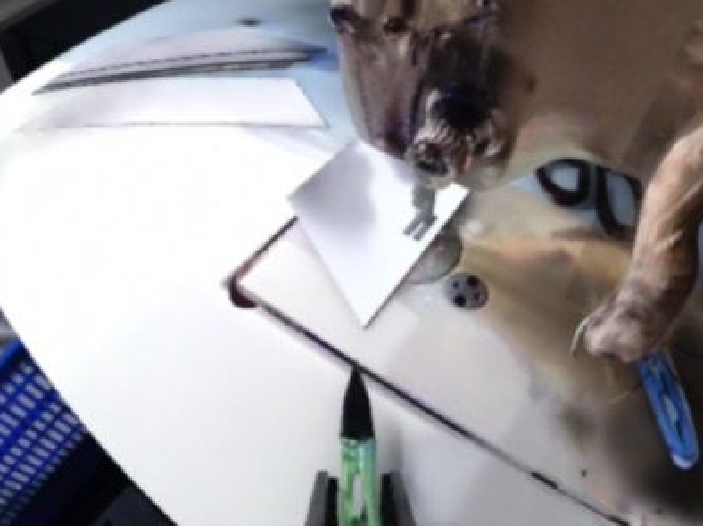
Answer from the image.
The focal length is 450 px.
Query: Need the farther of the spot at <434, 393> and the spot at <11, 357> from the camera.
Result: spot at <11, 357>
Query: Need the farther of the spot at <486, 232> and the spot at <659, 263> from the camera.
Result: spot at <486, 232>
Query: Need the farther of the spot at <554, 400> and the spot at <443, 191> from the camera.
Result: spot at <443, 191>
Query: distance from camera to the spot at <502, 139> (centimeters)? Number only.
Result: 13.8
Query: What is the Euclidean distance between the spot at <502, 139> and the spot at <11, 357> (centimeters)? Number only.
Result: 48.4
